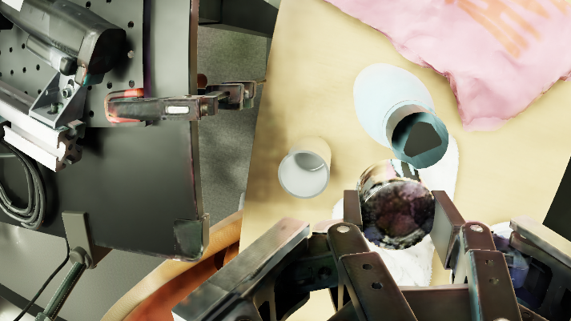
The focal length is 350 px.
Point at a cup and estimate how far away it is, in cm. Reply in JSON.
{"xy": [311, 167], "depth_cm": 46.7}
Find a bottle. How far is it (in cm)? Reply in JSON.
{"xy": [388, 115], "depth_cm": 21.0}
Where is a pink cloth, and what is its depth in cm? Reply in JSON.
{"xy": [484, 27], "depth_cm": 35.9}
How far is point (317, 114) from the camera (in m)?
0.45
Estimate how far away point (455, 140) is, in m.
0.44
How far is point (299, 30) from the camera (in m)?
0.40
